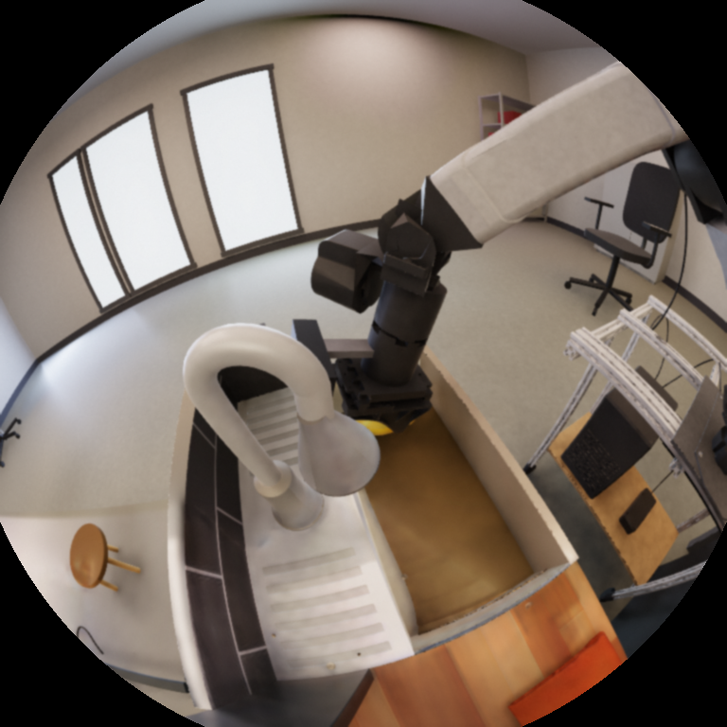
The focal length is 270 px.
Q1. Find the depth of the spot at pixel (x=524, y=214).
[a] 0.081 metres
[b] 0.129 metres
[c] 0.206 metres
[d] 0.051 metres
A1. b

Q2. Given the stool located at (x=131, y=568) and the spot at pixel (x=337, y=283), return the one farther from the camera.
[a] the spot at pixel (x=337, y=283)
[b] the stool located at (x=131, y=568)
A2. b

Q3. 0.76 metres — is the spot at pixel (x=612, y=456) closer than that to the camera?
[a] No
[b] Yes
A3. b

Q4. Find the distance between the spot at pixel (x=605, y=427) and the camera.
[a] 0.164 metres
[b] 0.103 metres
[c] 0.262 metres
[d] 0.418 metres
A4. d

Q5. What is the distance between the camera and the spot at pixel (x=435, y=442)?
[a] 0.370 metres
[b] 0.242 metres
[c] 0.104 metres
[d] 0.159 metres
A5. a

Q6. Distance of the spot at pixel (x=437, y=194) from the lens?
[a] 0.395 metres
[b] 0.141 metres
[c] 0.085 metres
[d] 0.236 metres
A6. b

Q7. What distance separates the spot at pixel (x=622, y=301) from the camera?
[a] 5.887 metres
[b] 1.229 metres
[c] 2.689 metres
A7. b

